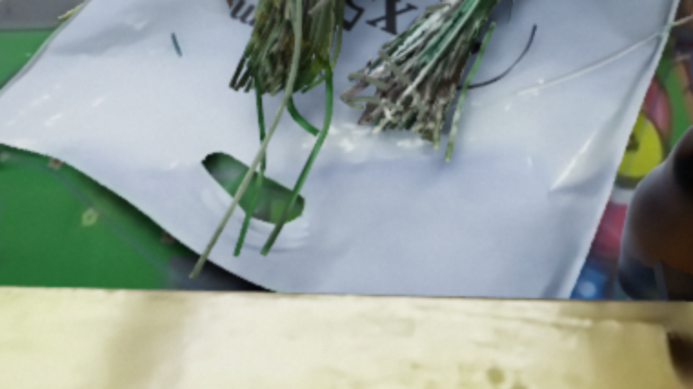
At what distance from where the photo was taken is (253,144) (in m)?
0.45

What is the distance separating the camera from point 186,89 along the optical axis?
47.3 centimetres

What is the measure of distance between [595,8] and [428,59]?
0.422ft

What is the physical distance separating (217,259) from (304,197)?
0.07 meters

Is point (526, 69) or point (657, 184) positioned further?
point (526, 69)

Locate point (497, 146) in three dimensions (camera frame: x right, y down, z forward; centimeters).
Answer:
(9.8, -3.1, 43.1)

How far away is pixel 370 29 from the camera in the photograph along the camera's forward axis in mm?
487

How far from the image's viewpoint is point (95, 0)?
50.9cm

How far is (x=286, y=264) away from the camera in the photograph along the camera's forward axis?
406 millimetres

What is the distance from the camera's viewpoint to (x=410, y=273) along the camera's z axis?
0.39m

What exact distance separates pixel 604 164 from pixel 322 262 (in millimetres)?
186

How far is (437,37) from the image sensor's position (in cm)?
44.8

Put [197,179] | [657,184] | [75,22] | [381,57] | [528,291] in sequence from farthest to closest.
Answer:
[75,22], [381,57], [197,179], [528,291], [657,184]

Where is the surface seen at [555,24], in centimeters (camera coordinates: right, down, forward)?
(14.9, -12.1, 46.8)

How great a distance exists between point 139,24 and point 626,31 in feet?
1.14

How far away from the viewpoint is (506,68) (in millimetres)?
461

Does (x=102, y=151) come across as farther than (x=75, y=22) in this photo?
No

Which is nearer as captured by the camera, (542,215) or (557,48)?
(542,215)

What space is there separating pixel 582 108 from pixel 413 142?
0.370 ft

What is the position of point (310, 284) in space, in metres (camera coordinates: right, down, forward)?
(-0.021, 0.052, 0.399)

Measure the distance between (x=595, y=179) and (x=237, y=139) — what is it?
0.760ft

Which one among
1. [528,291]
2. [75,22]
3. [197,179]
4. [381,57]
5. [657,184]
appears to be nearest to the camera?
[657,184]

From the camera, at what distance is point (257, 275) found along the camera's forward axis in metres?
0.40
